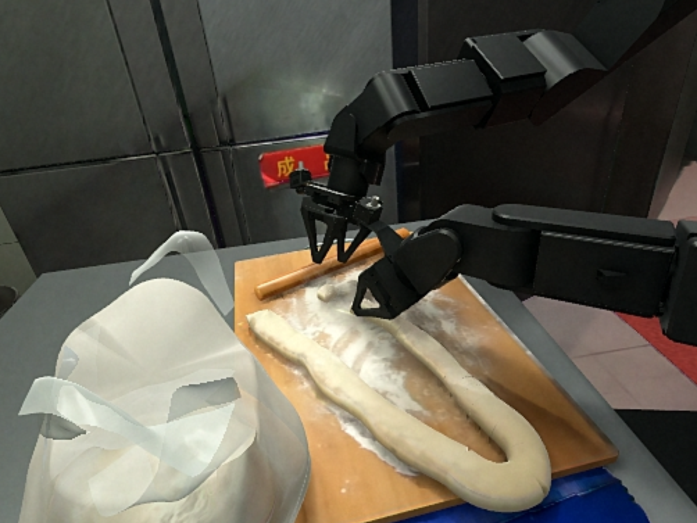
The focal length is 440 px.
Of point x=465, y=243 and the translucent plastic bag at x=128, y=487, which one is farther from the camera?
point x=465, y=243
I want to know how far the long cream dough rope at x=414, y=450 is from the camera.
38.7 cm
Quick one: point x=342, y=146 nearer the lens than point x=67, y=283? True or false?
true
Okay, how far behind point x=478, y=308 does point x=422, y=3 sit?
56.7 cm
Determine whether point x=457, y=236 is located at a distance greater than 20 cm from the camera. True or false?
true
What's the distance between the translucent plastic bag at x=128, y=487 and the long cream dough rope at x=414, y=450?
23.5 cm
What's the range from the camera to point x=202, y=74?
121.2 cm
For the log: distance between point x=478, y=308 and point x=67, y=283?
70.8 cm
